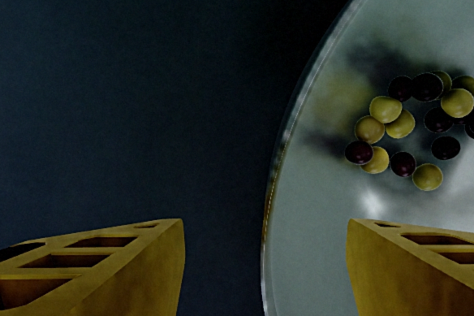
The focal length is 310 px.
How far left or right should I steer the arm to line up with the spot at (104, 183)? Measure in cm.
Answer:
left by 8.2 cm
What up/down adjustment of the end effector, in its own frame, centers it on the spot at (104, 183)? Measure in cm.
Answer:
down by 1.8 cm
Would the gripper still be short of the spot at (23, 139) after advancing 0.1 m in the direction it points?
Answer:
no
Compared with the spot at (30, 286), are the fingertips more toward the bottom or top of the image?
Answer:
top
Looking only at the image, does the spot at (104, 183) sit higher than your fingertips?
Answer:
yes
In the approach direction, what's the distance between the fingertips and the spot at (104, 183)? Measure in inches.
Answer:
approximately 2.8 in
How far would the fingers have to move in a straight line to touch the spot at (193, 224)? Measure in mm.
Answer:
approximately 97 mm
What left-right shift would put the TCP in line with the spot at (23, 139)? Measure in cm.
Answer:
left by 11.5 cm
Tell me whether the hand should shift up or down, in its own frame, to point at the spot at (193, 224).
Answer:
down
